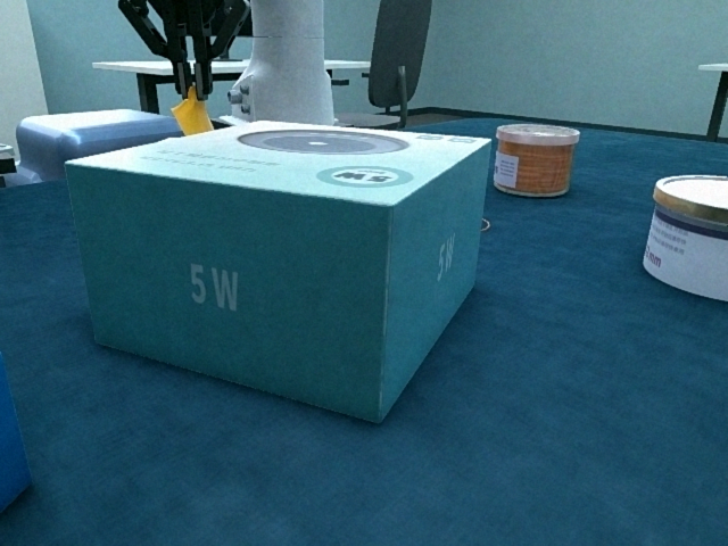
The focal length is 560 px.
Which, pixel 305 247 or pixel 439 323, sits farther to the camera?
pixel 439 323

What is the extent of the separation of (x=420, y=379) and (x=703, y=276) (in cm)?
21.1

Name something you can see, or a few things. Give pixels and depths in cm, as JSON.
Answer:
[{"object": "teal box", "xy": [247, 249], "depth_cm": 23.0}, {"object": "brown jar", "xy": [512, 159], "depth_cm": 57.7}]

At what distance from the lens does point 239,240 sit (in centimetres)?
23.0

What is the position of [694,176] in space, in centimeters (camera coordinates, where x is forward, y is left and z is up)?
(41.2, -24.2, 7.0)

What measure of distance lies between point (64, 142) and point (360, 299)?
717 mm

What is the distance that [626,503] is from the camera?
0.647 ft

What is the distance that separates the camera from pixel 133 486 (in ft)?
0.66

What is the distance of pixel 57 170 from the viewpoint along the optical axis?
797 millimetres

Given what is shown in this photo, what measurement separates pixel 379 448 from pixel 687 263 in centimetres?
25.5

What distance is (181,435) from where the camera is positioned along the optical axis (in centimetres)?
22.8

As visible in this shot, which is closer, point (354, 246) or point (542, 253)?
point (354, 246)

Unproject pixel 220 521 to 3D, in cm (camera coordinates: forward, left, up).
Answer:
(18.8, 4.8, -8.3)

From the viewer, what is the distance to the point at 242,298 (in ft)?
0.79

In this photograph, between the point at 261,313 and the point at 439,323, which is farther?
the point at 439,323

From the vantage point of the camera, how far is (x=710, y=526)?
18.9 centimetres

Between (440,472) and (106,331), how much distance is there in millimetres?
182

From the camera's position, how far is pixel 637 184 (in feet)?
2.10
